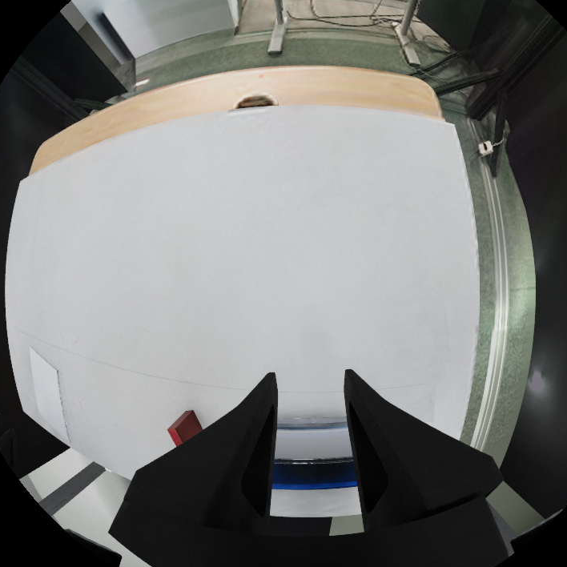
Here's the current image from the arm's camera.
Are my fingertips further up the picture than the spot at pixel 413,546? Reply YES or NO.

YES

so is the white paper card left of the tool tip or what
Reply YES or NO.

YES

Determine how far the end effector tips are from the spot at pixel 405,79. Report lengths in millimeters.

386 millimeters

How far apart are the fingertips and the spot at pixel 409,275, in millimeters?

157 millimeters

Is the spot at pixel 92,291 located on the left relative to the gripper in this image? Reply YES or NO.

YES

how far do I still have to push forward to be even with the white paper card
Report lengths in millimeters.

66 millimeters

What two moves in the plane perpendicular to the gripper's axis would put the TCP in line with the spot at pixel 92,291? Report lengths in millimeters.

left: 260 millimeters / down: 15 millimeters

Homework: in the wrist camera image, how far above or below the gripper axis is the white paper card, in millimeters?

down: 141 millimeters

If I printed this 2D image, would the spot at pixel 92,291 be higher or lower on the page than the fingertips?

higher

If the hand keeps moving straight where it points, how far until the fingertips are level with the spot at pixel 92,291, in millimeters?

119 millimeters

